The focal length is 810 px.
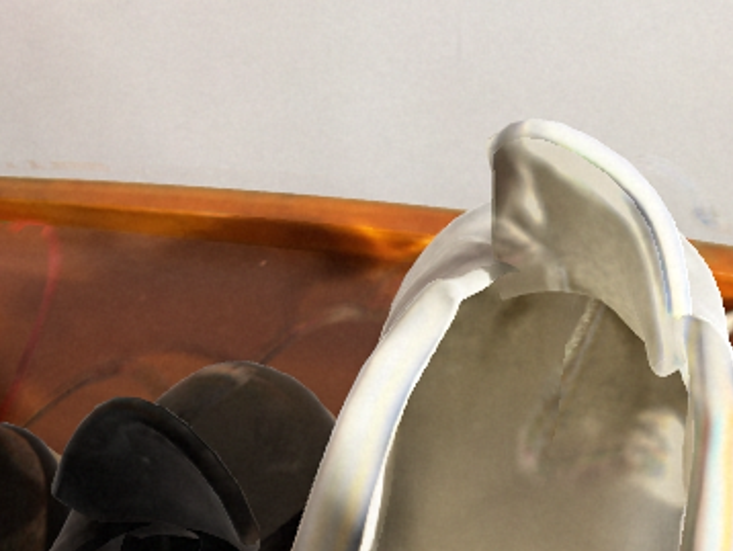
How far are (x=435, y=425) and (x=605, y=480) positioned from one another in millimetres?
43

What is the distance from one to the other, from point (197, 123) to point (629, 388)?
1.295 feet

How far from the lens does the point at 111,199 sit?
46.9cm

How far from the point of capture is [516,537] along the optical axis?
15.8 cm

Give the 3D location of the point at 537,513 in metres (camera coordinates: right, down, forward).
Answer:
(0.036, 0.051, 0.163)

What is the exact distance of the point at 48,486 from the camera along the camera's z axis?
0.889 feet

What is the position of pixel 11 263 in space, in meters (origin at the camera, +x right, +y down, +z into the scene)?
(-0.219, -0.012, 0.466)

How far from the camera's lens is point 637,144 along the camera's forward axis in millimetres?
439

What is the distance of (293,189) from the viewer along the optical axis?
1.754 feet

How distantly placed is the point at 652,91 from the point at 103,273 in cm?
32.2

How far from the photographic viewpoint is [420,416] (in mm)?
191

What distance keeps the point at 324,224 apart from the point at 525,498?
0.277 m

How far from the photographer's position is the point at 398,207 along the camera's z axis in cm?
43.2

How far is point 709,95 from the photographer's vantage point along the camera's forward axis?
1.328 feet

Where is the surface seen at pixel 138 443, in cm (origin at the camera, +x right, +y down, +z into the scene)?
(-5.4, 3.8, 18.2)

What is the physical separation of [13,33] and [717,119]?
0.459 meters

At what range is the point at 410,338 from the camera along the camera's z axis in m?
0.106
